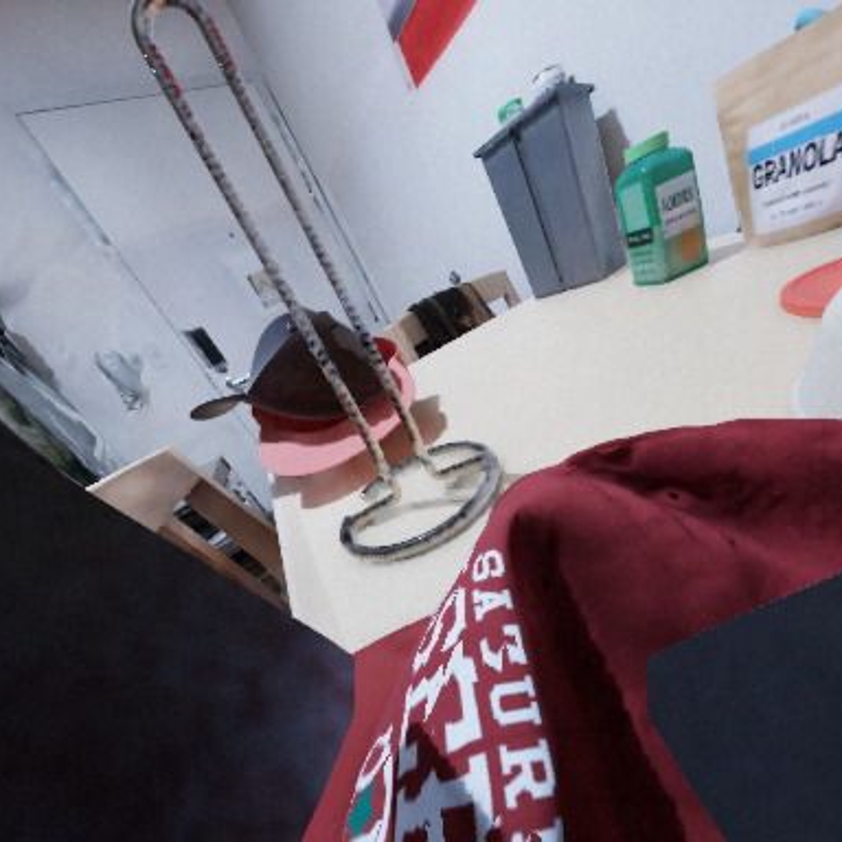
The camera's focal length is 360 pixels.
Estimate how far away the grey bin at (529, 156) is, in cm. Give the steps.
Real size ≈ 23.6 cm
Opposite edges: (499, 206), (607, 174)
Size in pixels = sqrt((607 - 499)^2 + (206 - 174)^2) = 113 px
Depth = focal length * real size / size in pixels = 360 * 23.6 / 113 = 75.2 cm
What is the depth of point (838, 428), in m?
0.096
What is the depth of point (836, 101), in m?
0.397
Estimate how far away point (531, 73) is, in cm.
82.9
